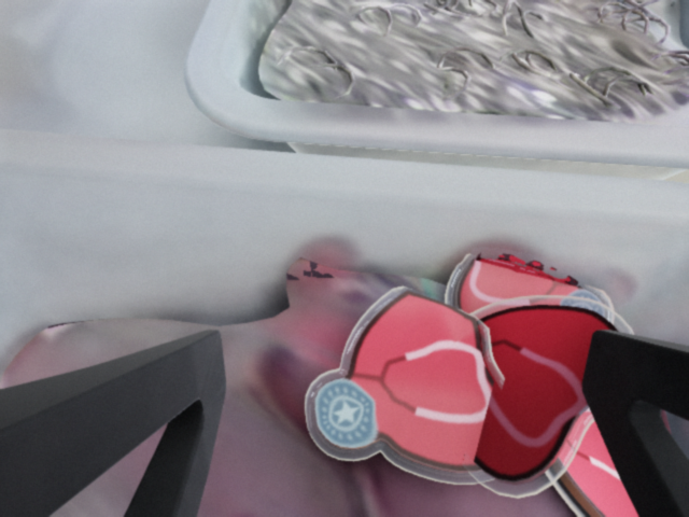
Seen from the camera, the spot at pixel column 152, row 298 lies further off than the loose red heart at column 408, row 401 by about 6.0 centimetres.
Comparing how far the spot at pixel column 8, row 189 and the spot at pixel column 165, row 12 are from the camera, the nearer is the spot at pixel column 8, row 189.
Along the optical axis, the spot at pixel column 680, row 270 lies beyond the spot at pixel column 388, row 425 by 3.2 centimetres.
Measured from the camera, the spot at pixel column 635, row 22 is 23.5 centimetres away.
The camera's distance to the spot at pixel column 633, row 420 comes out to 7.9 centimetres.
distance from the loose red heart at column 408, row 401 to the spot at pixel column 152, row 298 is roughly 11.2 centimetres
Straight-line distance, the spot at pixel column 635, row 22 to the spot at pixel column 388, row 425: 24.3 centimetres.
